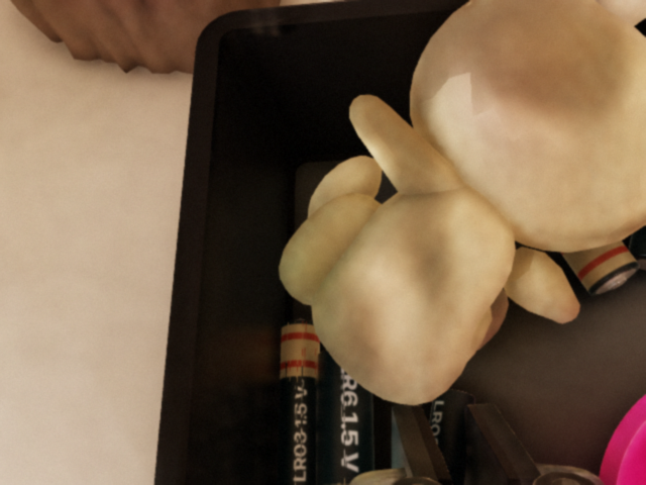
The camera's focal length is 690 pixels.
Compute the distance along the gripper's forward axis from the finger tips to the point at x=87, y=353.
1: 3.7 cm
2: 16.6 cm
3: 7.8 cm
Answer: 1
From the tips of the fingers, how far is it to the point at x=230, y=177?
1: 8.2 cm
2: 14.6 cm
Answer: 1
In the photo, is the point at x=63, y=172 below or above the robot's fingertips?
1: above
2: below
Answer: 1
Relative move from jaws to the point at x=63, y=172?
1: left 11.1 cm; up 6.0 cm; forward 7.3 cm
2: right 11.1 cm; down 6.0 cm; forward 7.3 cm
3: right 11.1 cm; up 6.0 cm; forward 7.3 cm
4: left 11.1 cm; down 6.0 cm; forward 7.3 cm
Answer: 1
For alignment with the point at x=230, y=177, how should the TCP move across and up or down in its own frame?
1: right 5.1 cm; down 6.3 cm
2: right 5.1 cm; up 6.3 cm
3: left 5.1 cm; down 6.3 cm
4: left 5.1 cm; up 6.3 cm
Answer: 4
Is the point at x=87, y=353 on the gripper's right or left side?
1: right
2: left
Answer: 2
